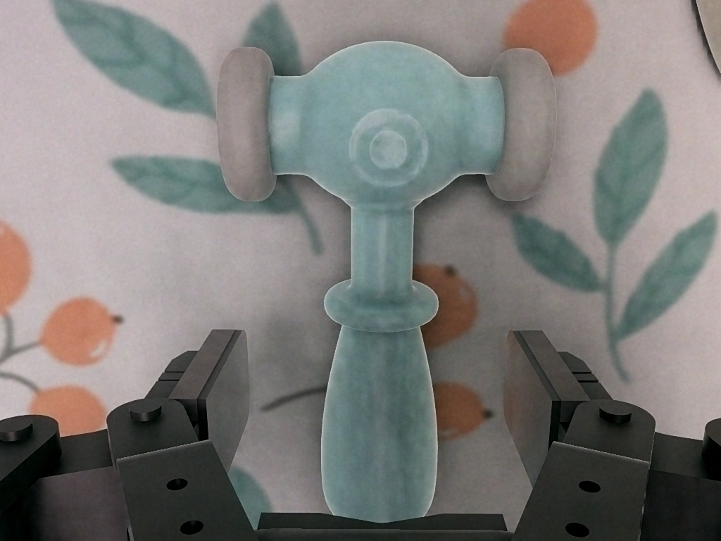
- In the end effector's frame, what displacement reaches the point at (14, 401)? Reply in plain English.
- Travel 104 mm left, 27 mm down and 39 mm forward.
- In the end effector's frame, what displacement reaches the point at (183, 130)? Reply in plain English.
- Travel 50 mm left, 50 mm up and 40 mm forward.
- In the end effector's frame, what displacement reaches the point at (346, 468)? Reply in plain English.
- Travel 7 mm left, 29 mm down and 9 mm forward.
